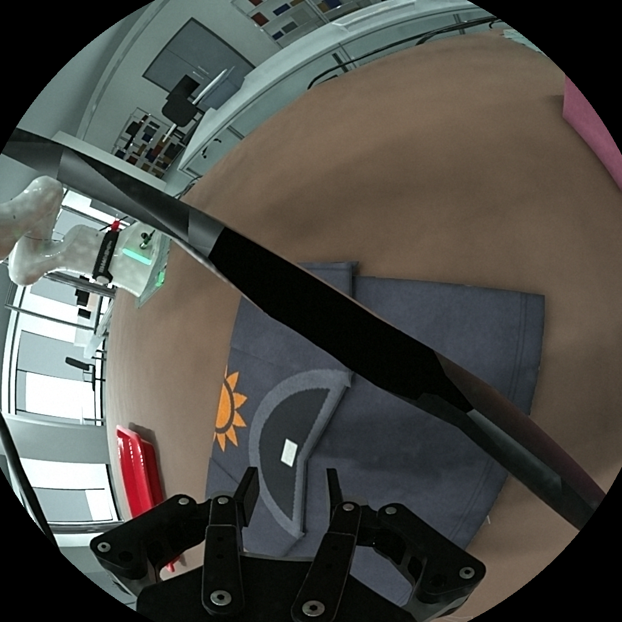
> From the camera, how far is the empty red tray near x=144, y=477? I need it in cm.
28.7 centimeters
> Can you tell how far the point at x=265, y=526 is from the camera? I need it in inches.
6.4 inches
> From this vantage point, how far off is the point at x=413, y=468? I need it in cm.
12.4 centimeters
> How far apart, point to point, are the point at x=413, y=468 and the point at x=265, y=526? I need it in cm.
16.0 centimeters
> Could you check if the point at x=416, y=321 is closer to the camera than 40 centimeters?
yes
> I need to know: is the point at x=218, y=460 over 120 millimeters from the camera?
yes
